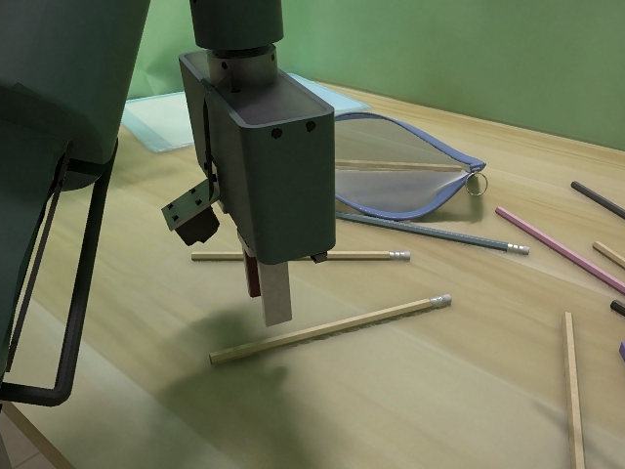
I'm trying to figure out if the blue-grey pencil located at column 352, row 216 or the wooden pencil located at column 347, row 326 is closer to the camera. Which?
wooden pencil

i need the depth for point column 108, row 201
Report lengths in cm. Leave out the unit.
63.6

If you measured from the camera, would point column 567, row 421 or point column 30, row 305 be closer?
point column 567, row 421

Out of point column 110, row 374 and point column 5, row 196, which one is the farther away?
point column 110, row 374

